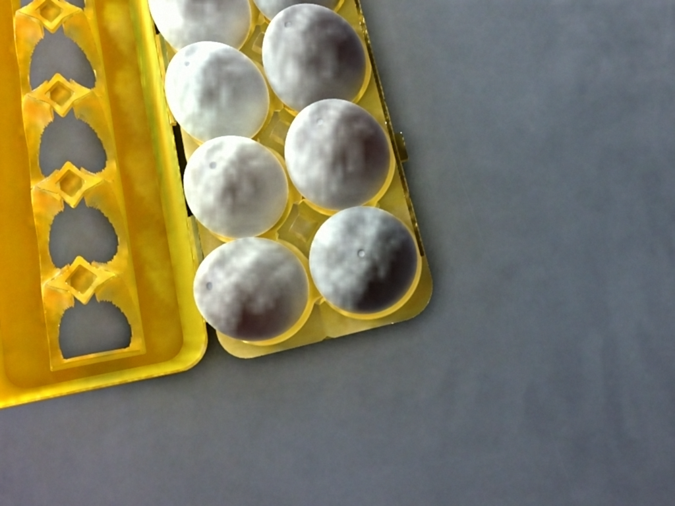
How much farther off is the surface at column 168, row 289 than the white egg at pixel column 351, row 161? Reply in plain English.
From the viewpoint, the surface at column 168, row 289 is farther than the white egg at pixel column 351, row 161 by approximately 6.5cm.

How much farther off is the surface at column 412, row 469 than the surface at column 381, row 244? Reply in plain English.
From the viewpoint, the surface at column 412, row 469 is farther than the surface at column 381, row 244 by approximately 4.3cm.

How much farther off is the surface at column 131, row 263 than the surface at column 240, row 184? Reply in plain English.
From the viewpoint, the surface at column 131, row 263 is farther than the surface at column 240, row 184 by approximately 5.6cm.

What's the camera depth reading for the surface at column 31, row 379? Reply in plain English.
The distance from the camera to the surface at column 31, row 379 is 25.1cm.

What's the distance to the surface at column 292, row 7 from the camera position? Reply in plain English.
From the lens, the surface at column 292, row 7 is about 22.1cm away.

